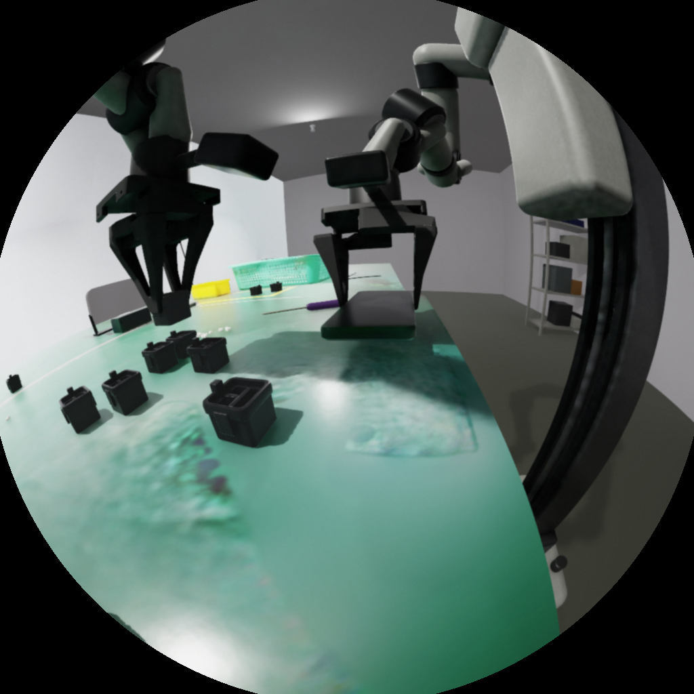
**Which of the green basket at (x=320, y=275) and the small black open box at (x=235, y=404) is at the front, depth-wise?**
small black open box

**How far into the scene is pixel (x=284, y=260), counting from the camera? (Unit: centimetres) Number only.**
76.2

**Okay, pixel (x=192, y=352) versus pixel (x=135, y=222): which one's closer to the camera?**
pixel (x=135, y=222)

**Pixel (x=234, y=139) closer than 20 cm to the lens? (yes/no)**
yes

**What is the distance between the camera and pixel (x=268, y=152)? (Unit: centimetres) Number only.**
11.7

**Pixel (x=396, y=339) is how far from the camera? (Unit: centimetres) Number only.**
16.5

